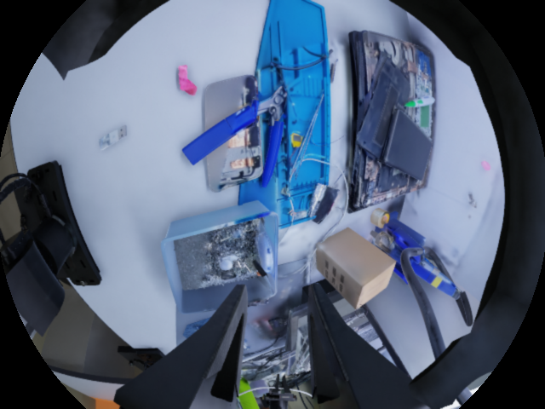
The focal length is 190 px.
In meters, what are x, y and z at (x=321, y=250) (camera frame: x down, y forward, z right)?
(0.084, 0.336, 0.090)

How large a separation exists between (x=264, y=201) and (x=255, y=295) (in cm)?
15.2

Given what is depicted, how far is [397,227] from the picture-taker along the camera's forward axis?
36.3 cm

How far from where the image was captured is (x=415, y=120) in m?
0.269

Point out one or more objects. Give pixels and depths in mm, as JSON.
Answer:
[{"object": "dark cover plate", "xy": [380, 102], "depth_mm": 226}, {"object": "dark grey rectangular slab", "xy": [412, 141], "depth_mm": 269}, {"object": "light blue plastic tray", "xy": [238, 213], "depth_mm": 232}, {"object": "brown cardboard box", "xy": [370, 268], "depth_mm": 270}, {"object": "small bent pink strip", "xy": [185, 82], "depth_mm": 165}, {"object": "open laptop chassis", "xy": [415, 56], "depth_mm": 217}]

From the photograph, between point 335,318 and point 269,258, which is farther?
point 269,258

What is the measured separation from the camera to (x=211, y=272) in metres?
0.276

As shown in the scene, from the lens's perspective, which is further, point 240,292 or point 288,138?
point 288,138

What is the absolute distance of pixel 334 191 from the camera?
0.986 ft

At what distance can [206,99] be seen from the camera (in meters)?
0.186

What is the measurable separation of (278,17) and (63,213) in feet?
1.263

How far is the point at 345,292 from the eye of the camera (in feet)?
0.982

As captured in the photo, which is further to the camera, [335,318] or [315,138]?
[315,138]

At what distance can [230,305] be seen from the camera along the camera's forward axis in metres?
0.072

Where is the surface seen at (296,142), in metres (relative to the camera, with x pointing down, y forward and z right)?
(-0.084, 0.248, 0.033)

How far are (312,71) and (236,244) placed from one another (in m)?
0.273

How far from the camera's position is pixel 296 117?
0.237m

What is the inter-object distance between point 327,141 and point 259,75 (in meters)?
0.136
